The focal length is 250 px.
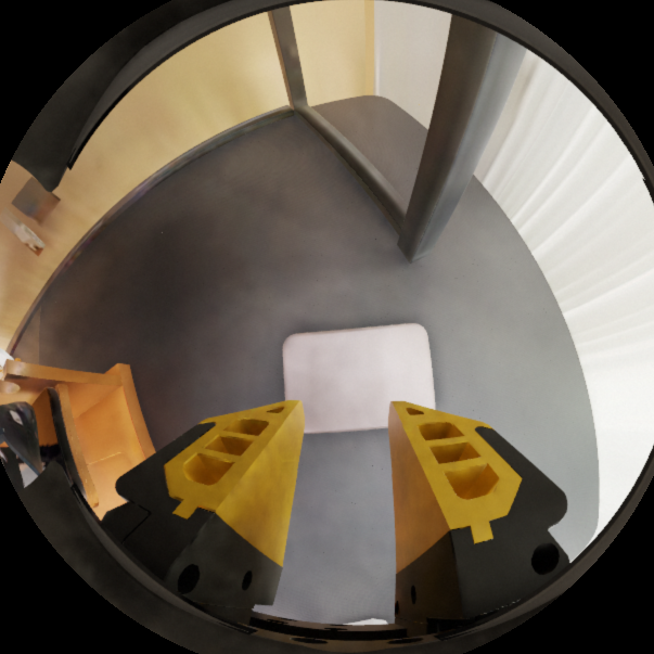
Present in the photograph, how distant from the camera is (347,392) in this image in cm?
13.6

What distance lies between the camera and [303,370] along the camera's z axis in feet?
0.464

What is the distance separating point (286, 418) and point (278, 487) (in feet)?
0.074

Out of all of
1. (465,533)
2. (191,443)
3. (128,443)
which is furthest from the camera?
(128,443)

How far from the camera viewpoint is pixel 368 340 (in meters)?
0.141

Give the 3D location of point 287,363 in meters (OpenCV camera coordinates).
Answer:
(-0.023, 0.022, 0.143)

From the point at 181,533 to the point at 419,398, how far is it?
0.131m

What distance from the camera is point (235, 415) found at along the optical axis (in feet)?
0.239

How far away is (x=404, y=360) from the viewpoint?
13.7 centimetres

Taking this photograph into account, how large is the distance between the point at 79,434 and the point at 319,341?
260 mm

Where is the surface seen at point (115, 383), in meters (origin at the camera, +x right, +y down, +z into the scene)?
(-0.162, 0.044, 0.137)

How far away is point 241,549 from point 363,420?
0.341 feet

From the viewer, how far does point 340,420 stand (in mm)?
133

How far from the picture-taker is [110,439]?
0.135 meters

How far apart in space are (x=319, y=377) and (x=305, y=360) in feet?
0.043

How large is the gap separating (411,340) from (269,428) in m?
0.101

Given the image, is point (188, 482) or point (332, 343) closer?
point (188, 482)

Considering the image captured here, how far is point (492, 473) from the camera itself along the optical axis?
3.7cm

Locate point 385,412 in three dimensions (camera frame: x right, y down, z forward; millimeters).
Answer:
(33, 49, 132)

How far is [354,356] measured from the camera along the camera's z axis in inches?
5.52

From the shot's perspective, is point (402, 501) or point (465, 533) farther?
point (402, 501)

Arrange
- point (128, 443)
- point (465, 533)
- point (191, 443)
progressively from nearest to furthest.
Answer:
point (465, 533), point (191, 443), point (128, 443)

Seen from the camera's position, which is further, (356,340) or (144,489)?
(356,340)
